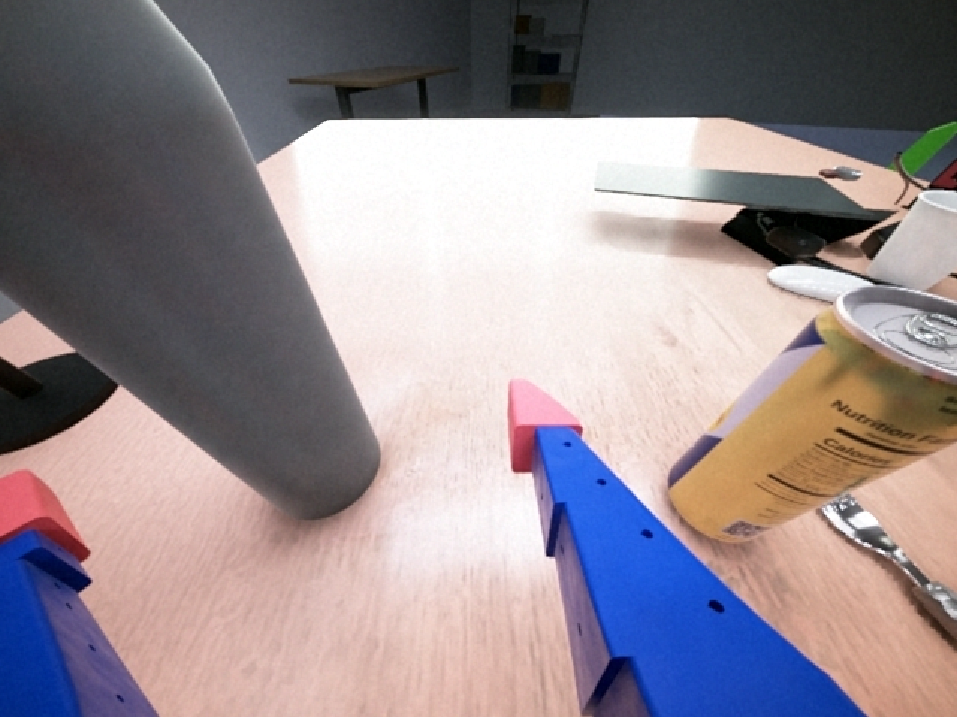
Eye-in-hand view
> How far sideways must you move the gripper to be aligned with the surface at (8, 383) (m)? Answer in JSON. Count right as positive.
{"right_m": -0.348}
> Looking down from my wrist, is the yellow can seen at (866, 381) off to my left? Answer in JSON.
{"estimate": false}
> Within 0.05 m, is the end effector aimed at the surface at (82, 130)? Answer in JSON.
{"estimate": false}
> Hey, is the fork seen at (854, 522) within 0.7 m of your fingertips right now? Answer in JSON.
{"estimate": true}
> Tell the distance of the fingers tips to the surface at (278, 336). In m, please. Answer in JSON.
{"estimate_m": 0.075}
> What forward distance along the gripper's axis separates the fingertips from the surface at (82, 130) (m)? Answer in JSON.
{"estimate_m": 0.008}
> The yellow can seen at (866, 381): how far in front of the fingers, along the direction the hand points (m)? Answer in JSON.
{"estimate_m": 0.012}
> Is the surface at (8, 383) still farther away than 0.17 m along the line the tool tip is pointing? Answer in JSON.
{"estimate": false}
